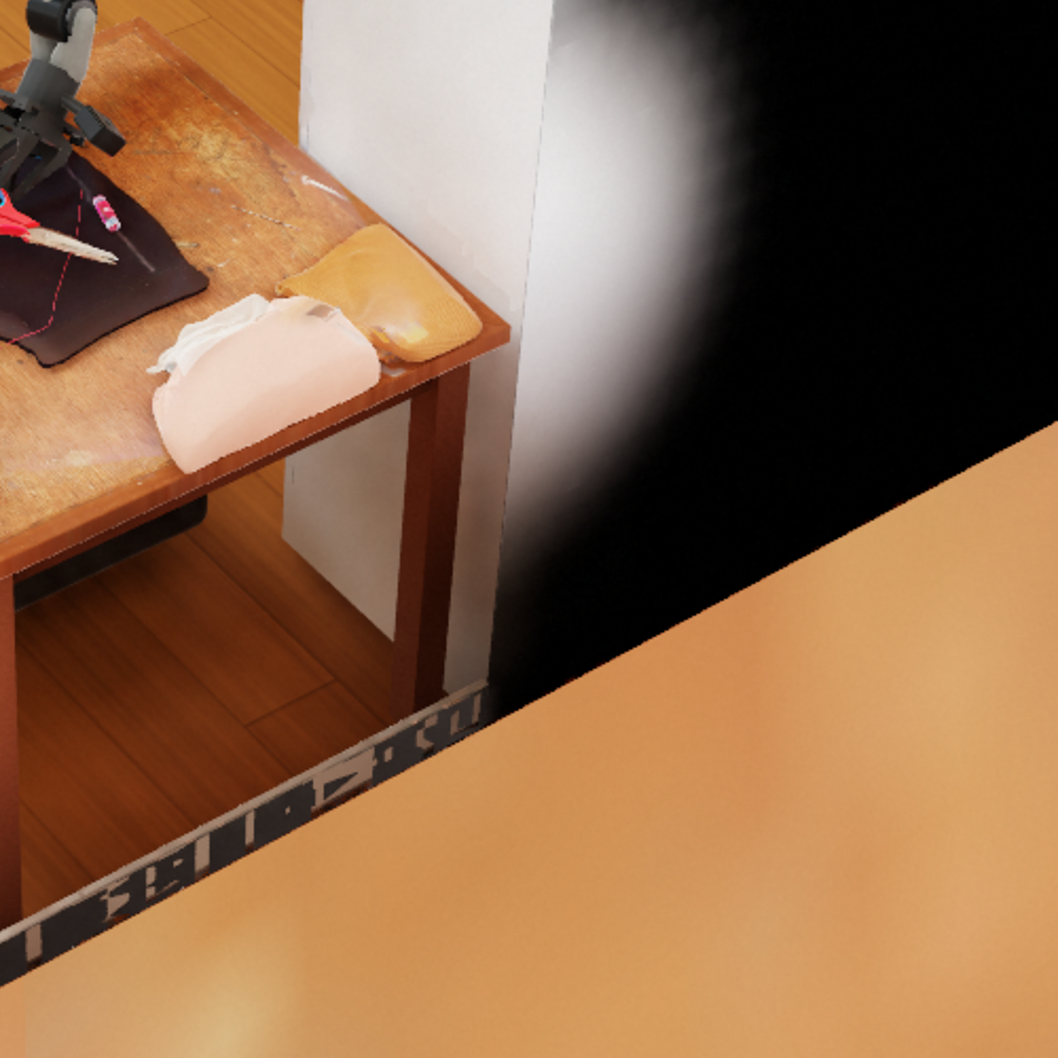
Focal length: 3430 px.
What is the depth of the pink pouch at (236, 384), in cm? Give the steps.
Physical span ≈ 21.7 cm
Edge pixels: (156, 422), (357, 328)
Apparent span = √((357 − 156)² + (422 − 328)²) = 222 px
Depth = focal length × physical span ÷ apparent span = 3430 × 21.7 ÷ 222 = 335.3 cm
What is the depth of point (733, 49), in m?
3.40
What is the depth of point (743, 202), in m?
3.56
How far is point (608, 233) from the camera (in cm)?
343.6
